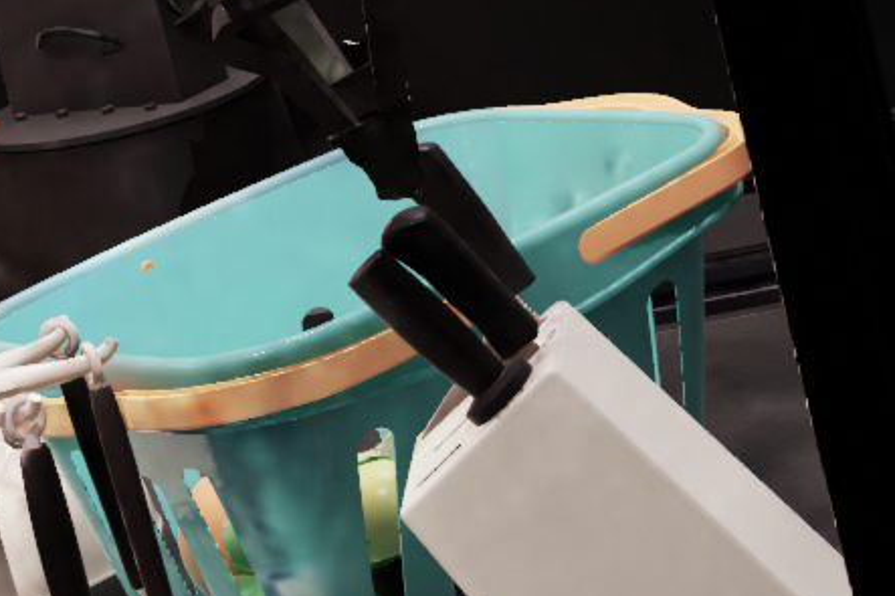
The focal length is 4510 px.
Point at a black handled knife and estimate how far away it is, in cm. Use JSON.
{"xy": [435, 241], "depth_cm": 127.7}
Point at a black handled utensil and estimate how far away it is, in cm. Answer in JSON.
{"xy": [43, 489], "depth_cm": 110.2}
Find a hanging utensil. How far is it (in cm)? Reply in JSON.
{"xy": [122, 457], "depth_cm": 113.6}
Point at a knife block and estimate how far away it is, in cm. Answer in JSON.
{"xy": [590, 538], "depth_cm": 128.1}
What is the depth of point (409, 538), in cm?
144.7
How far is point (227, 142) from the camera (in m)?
1.780
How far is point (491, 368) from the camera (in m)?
1.276
